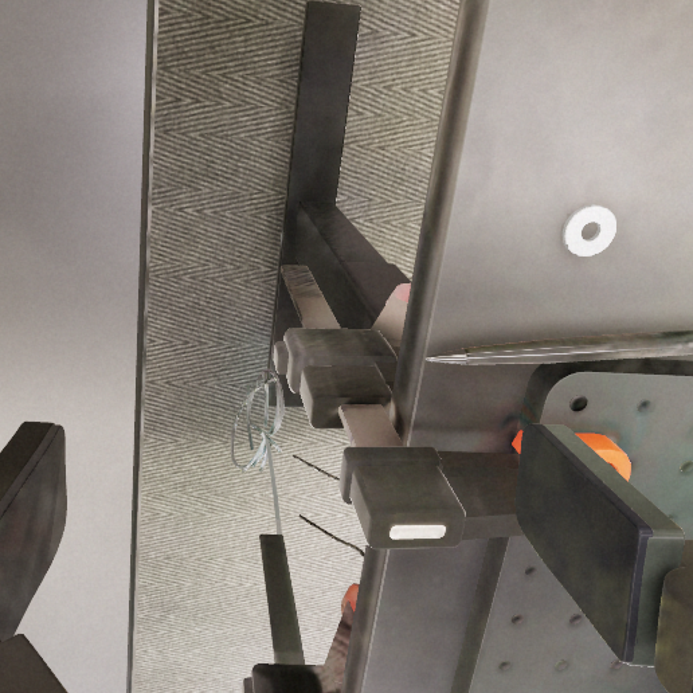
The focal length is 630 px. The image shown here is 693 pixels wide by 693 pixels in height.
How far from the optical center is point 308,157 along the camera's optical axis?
2.847 feet

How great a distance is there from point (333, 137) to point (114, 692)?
0.723 metres

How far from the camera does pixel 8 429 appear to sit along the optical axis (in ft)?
0.792

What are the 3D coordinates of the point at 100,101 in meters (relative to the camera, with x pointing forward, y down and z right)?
(0.195, -0.084, -0.085)

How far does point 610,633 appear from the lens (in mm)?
104

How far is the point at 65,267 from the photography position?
218 mm

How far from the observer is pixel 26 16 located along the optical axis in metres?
0.178

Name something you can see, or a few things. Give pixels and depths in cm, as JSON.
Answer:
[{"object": "pen", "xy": [631, 341], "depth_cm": 24.8}, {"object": "washer", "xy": [571, 243], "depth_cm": 23.1}]

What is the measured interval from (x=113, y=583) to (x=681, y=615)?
0.255 metres

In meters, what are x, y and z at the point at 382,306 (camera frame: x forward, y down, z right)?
(0.545, -0.039, 0.024)

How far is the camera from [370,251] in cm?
70.2

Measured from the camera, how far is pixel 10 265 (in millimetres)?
213

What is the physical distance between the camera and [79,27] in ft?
0.602

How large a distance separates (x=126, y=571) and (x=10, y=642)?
9.66 inches
